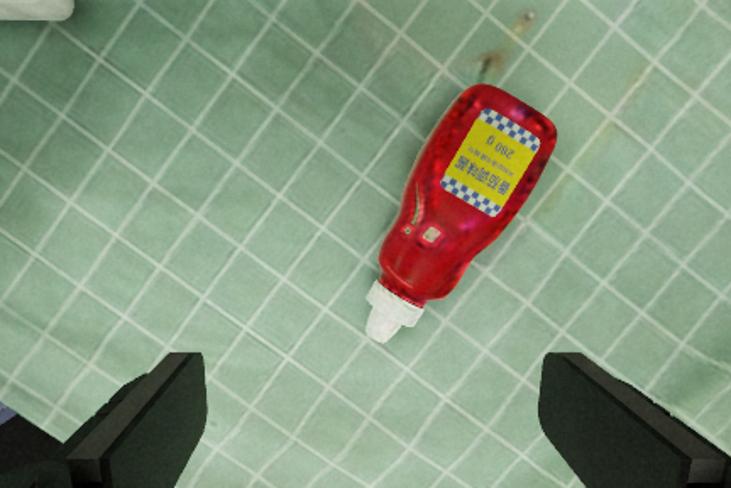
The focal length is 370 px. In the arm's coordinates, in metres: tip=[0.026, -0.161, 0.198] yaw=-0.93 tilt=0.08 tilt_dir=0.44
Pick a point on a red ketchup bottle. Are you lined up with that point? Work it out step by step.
Red ketchup bottle: at (425, 246)
Spot straight below the gripper: (348, 266)
Error right in the picture ~ 0.047 m
Error up in the picture ~ 0.020 m
Picture right, in the arm's axes = (cos(yaw), sin(yaw)) = (cos(-0.93), sin(-0.93)) = (0.598, -0.802)
Picture up, in the arm's axes = (-sin(yaw), cos(yaw)) = (0.802, 0.598)
Move = error right * picture right + error up * picture up = 0.047 * (0.598, -0.802) + 0.020 * (0.802, 0.598) = (0.044, -0.026) m
Goal = tip + move = (0.026, -0.161) + (0.044, -0.026) = (0.070, -0.187) m
Distance to move = sqrt(0.044**2 + (-0.026)**2) = 0.051 m
Lined up (within 0.02 m)? 0.051 >= 0.02, so no
